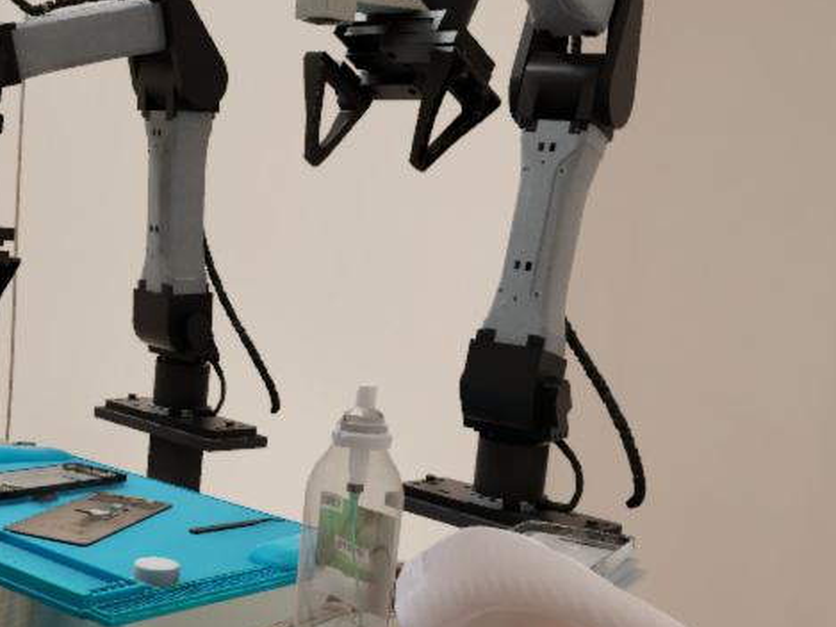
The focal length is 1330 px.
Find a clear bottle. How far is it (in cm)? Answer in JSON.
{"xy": [348, 618], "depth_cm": 79.3}
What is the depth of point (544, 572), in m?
0.67
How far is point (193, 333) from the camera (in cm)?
144.7
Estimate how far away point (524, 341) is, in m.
1.12
